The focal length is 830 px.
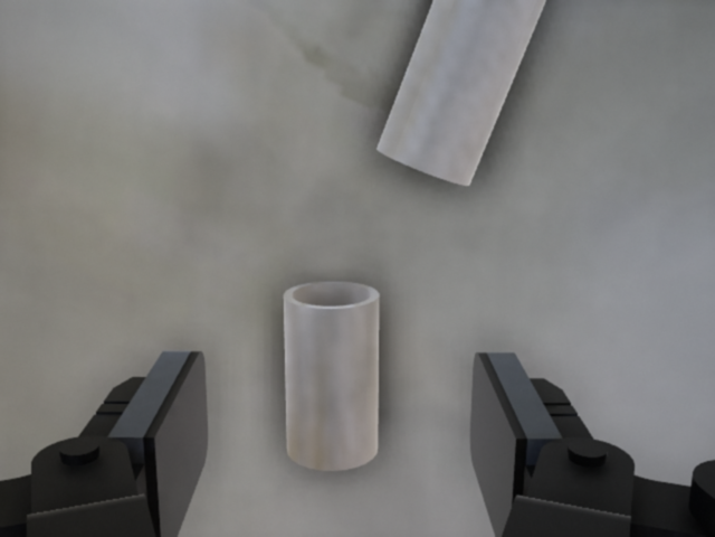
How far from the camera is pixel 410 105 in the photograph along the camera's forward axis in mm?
151

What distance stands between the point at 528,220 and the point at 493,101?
3.3cm

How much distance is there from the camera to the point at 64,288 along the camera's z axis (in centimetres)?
17.5

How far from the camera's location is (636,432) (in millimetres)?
188

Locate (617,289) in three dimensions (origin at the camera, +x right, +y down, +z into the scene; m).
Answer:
(0.056, 0.004, 0.179)

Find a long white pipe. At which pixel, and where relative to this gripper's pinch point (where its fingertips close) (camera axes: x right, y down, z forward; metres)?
(454, 116), offset (0.021, -0.052, -0.003)

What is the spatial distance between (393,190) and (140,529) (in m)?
0.102

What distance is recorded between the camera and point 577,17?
16.4 centimetres

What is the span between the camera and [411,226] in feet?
0.571

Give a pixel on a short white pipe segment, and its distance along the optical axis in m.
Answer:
[336, 333], 0.160 m

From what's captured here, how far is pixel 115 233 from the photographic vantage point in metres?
0.172

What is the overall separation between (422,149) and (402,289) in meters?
0.038

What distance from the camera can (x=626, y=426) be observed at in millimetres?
187

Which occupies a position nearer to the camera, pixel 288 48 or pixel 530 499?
pixel 530 499

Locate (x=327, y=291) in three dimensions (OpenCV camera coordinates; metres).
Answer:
(-0.006, 0.005, 0.176)

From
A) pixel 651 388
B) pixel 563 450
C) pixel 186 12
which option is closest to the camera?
pixel 563 450

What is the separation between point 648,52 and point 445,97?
0.048 metres

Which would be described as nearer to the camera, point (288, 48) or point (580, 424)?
point (580, 424)

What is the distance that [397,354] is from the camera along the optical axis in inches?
7.13
